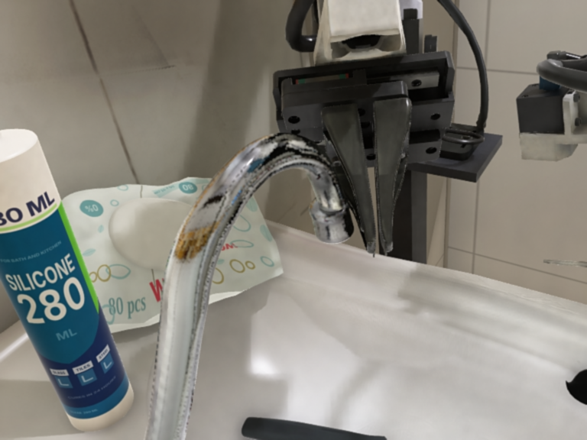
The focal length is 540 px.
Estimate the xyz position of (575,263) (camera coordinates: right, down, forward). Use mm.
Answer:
(209, 33, 397)

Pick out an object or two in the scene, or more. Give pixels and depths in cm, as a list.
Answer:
- chrome tap spout (181,284): 19.0 cm

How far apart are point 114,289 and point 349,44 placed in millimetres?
298

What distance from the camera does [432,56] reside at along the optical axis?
0.291 m

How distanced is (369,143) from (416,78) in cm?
4.9

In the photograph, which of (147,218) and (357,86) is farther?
(147,218)

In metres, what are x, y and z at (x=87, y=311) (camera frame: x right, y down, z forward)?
(-0.132, 0.059, 0.344)

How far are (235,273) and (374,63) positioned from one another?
24.3cm

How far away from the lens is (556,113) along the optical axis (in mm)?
341

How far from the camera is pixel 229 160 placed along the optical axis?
20.1 cm

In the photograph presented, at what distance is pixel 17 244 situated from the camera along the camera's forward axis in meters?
0.298

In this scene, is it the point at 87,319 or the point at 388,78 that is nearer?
the point at 388,78

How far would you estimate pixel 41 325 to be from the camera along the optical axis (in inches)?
12.98

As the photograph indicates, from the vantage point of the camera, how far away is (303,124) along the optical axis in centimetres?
30.2

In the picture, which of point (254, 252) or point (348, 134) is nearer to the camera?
point (348, 134)

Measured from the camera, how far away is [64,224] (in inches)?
12.54

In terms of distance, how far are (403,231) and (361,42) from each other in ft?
1.643

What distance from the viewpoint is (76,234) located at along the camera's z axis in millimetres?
464
